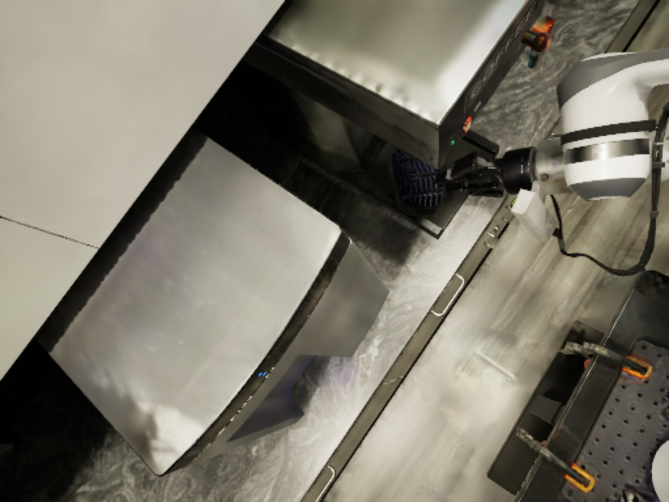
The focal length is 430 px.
Q: What's the distance to point [248, 289] from the camera position, in inches? Just the number.
A: 18.2
Q: Measure how far point [427, 361] and point [661, 255] are from each other. Answer in inches. Just the number.
A: 34.4
Q: Find the distance between point [222, 69] and the camera. Answer in inches. Just the number.
A: 18.5
Q: distance from point [222, 69] to point [194, 96], in inches? Just the number.
A: 1.7
Q: From where the camera stands, is point [427, 361] or point [194, 96] closer?
A: point [194, 96]
